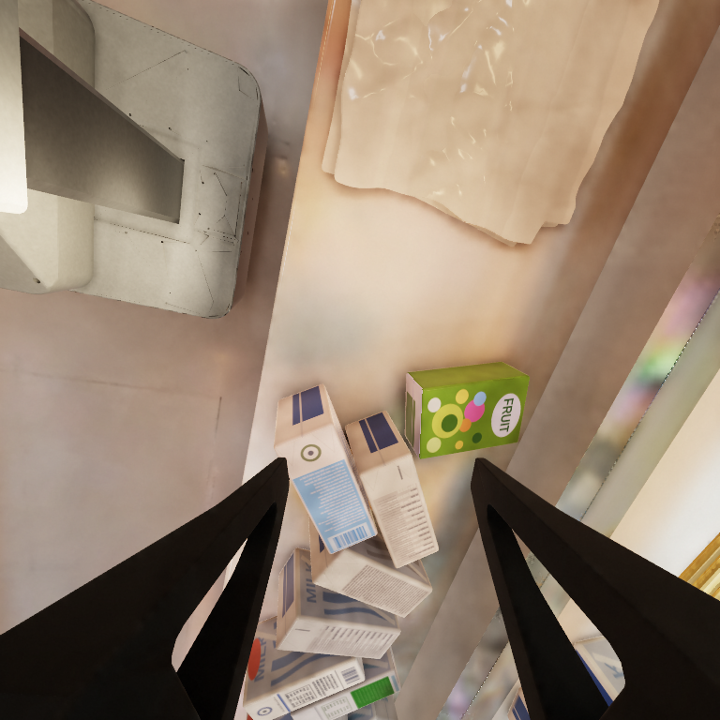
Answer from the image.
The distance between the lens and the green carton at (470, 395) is 23 cm.
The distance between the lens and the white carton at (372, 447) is 22 cm.
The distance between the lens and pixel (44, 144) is 28 cm.
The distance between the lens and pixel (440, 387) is 22 cm.
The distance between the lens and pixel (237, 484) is 116 cm.
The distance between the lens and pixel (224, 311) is 71 cm.
